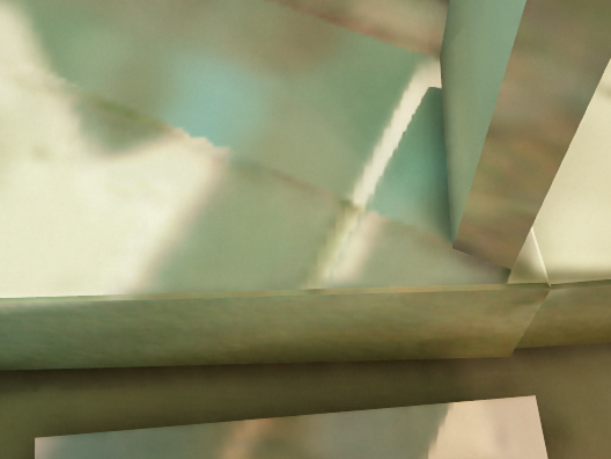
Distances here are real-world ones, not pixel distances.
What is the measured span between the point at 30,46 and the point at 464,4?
0.071 m

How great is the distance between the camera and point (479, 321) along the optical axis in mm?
146

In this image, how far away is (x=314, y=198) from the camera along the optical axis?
141 millimetres

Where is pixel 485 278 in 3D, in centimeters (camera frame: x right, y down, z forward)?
(2.6, 0.7, 13.5)

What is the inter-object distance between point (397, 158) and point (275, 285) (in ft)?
0.091

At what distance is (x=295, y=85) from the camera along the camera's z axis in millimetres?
150

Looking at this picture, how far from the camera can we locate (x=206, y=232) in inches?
5.43

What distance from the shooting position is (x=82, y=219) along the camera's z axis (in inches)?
5.46

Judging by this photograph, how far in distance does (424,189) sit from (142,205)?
4.2cm

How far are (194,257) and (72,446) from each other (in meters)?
0.032

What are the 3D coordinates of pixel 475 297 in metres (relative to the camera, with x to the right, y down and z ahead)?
(0.025, 0.010, 0.137)

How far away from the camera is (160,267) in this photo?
5.33 inches

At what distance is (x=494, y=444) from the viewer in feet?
0.436

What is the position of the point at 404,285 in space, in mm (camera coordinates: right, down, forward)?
(14, 8, 135)

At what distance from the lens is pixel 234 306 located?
137 mm

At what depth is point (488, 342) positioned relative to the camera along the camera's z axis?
15.4 centimetres

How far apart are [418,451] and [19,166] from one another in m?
0.073
